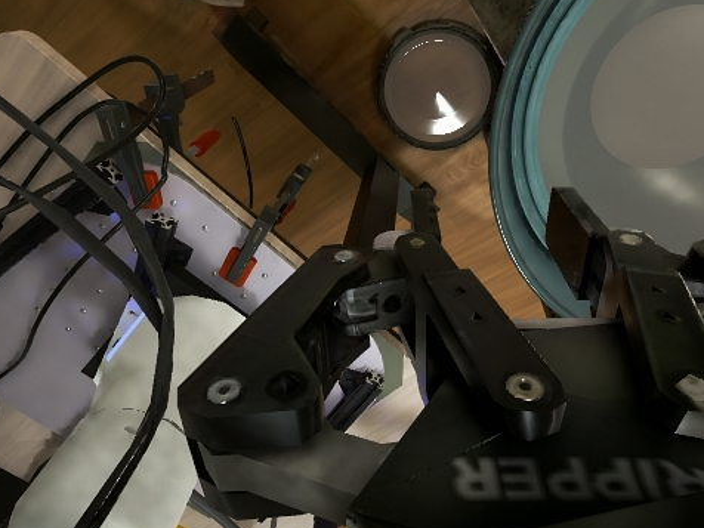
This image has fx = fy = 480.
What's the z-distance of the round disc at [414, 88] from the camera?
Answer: I'd estimate 117.6 cm.
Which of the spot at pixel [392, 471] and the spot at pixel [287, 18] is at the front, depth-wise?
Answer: The spot at pixel [392, 471] is nearer the lens.
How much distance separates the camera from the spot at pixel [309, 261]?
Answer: 11.8 cm, roughly.
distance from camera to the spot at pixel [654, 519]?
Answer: Somewhere near 4.1 cm.
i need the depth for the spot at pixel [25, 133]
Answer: 48.8 cm.
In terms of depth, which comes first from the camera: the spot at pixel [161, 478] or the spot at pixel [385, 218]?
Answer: The spot at pixel [161, 478] is in front.
